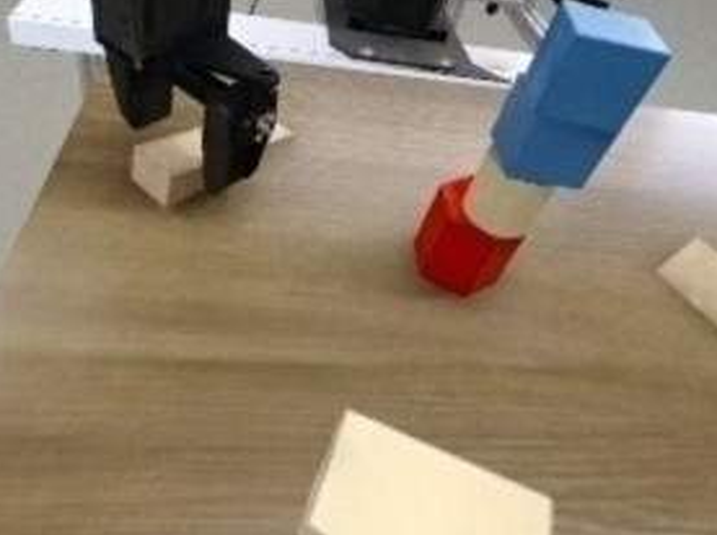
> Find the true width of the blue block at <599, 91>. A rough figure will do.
4 centimetres
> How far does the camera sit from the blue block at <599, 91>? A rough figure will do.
17 centimetres
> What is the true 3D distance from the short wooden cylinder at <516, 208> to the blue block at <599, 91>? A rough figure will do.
6 centimetres
